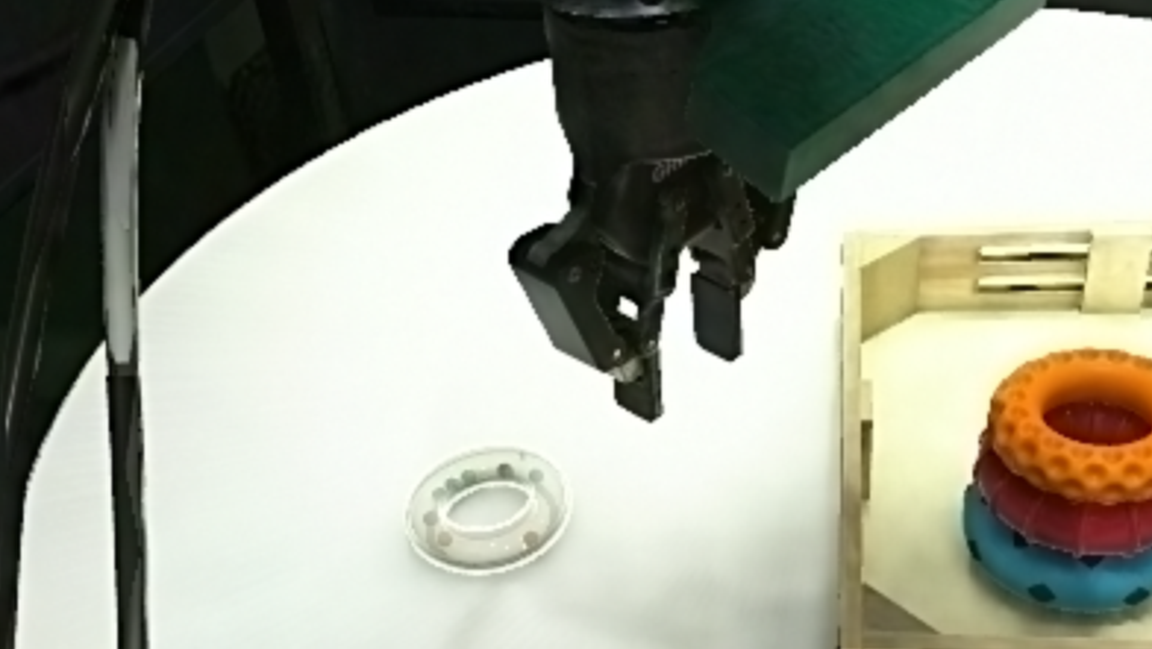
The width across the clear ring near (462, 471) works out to 0.081 meters.
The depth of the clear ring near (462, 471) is 0.664 meters.
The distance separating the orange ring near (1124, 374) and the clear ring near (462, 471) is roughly 0.313 meters.
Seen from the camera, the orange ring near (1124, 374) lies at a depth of 0.560 meters.
